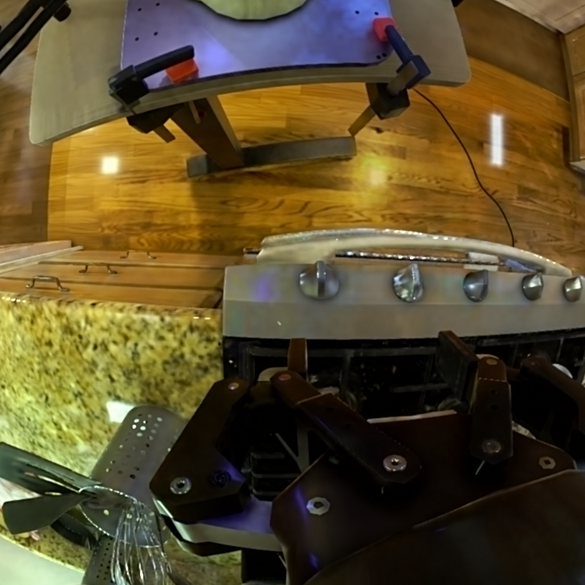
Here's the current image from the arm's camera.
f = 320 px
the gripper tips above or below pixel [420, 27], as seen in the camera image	Below.
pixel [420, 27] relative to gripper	11.6 cm to the right, 33.4 cm up, 23.4 cm forward.
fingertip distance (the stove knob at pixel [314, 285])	23.3 cm.
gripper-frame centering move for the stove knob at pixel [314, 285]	2.8 cm to the left, 2.3 cm down.
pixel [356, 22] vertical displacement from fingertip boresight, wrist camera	30.8 cm up.
